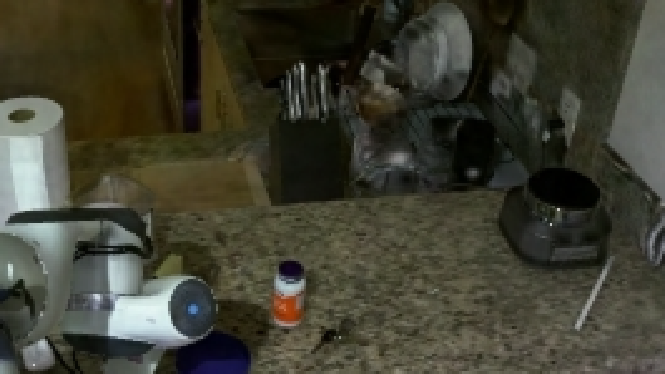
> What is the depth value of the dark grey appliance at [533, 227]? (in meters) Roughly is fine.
1.7 metres
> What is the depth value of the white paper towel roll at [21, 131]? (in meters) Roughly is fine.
1.4 metres
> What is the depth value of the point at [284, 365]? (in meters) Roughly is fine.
1.4 metres
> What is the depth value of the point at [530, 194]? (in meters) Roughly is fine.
1.7 metres
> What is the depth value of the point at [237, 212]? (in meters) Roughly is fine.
1.8 metres
